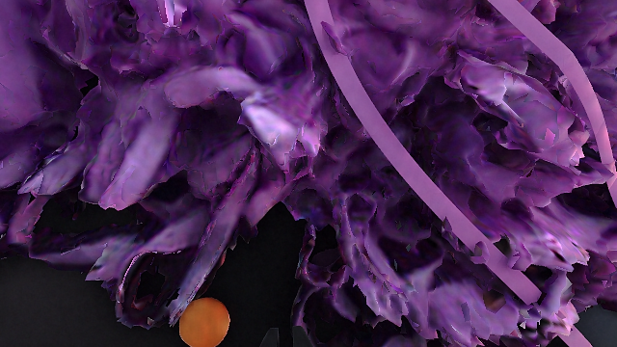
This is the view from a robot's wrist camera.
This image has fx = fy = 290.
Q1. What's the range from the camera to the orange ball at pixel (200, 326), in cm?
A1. 12.5 centimeters

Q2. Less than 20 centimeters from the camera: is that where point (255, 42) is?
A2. yep

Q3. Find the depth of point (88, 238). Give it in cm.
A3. 13.5 centimeters

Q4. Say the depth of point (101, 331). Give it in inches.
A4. 5.2 inches

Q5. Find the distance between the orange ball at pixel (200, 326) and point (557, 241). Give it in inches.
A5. 6.2 inches

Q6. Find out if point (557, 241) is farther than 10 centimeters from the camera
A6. yep

